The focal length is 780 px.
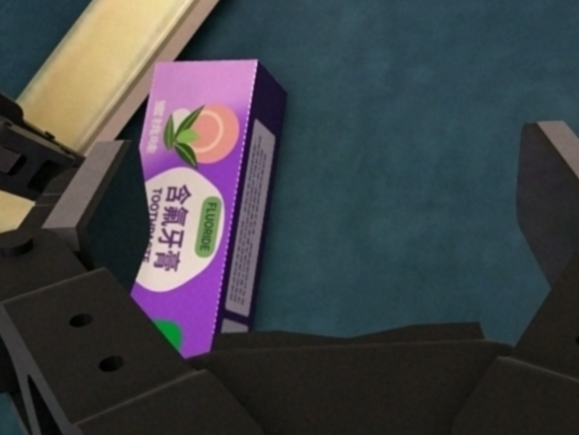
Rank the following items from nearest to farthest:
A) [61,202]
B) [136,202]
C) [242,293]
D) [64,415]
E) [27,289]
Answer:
[64,415]
[27,289]
[61,202]
[136,202]
[242,293]

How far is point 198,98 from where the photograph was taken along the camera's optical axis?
0.360 m

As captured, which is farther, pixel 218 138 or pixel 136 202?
pixel 218 138

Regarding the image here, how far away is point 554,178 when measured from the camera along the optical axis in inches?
5.02

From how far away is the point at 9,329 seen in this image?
89 millimetres

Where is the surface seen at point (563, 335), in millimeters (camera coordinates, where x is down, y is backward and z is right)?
(12, -76, 27)

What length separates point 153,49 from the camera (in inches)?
15.49

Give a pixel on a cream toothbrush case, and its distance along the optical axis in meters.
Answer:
(112, 133), 0.409 meters

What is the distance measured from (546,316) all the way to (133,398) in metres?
0.041

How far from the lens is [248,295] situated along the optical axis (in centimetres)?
35.6

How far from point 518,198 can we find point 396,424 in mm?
87

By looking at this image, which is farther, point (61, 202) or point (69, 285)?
point (61, 202)

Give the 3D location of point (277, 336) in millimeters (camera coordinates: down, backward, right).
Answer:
(14, -91, -1)

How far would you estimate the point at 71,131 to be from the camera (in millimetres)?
397

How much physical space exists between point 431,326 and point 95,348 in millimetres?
38

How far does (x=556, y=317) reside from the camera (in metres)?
0.079

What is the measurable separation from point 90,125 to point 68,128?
13 millimetres

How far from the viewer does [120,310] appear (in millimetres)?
85
